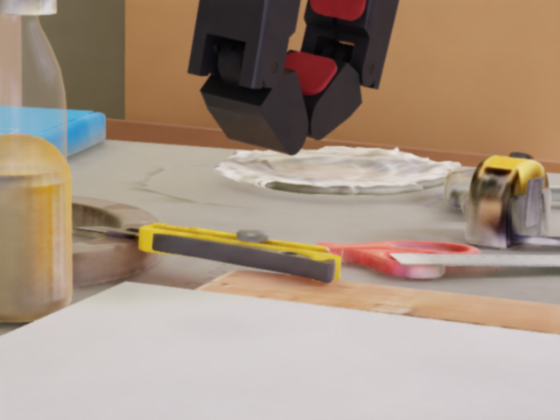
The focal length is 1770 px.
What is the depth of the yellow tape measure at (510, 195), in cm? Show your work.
True size ≈ 6.2 cm
Opposite edges: (508, 156), (513, 247)
Apparent size = √((513 - 508)² + (247 - 156)²) = 91 px
Depth = focal length × true size / apparent size = 1770 × 6.2 / 91 = 120.6 cm
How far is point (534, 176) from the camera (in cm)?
120.7
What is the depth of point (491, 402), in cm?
77.6
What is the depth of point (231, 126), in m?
0.941
